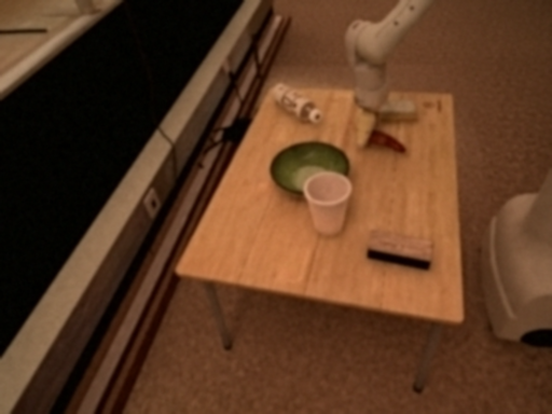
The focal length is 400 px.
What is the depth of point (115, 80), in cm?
121.5
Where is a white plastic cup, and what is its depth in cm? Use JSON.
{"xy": [327, 209], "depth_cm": 84.5}
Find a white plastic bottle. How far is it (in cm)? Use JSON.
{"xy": [303, 111], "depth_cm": 122.2}
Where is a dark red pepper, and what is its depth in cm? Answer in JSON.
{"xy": [383, 138], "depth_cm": 111.1}
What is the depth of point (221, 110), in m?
2.08
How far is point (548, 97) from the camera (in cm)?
195.9
